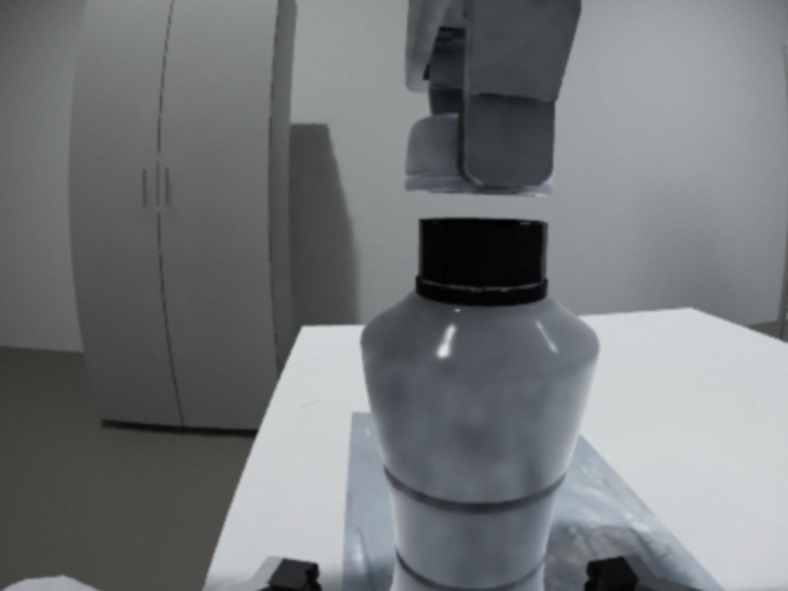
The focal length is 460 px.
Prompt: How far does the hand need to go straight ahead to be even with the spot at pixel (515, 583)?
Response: 6 millimeters

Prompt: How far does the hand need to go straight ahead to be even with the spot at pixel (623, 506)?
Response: 141 millimeters

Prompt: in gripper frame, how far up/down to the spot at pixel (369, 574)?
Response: down by 60 millimeters

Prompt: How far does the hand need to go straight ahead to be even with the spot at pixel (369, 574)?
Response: 90 millimeters

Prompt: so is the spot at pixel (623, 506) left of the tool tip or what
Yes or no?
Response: no

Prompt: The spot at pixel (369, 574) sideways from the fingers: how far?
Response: left by 41 millimeters

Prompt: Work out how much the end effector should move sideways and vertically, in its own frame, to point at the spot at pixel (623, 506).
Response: right by 111 millimeters; down by 50 millimeters

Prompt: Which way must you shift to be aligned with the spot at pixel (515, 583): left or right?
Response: right

